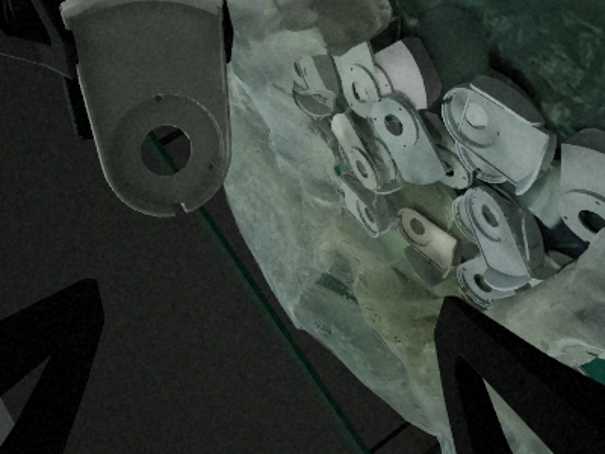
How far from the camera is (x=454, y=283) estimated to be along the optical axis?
1.784ft

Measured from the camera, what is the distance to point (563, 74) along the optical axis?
27.5cm

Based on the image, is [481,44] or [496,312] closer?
[481,44]

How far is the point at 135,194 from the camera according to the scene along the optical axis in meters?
0.187

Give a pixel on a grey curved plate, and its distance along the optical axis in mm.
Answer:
[492,91], 313 mm

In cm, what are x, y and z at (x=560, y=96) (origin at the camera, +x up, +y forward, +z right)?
(7.9, 28.5, 15.5)

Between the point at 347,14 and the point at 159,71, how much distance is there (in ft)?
0.755

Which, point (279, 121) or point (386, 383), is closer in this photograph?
point (279, 121)

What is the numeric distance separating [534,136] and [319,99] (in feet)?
0.801

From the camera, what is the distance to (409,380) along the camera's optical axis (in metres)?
0.552

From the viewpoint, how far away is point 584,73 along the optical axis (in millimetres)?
264

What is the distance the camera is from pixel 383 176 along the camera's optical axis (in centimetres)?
48.0

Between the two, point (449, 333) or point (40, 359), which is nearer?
point (40, 359)

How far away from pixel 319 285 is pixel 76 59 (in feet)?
1.291

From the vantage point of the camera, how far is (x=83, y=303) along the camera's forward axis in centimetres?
10.5

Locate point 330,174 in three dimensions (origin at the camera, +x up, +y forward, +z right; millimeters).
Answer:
(50, 446, 27)

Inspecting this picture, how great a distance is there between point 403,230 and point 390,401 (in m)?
0.219

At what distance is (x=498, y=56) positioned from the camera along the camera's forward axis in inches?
12.07
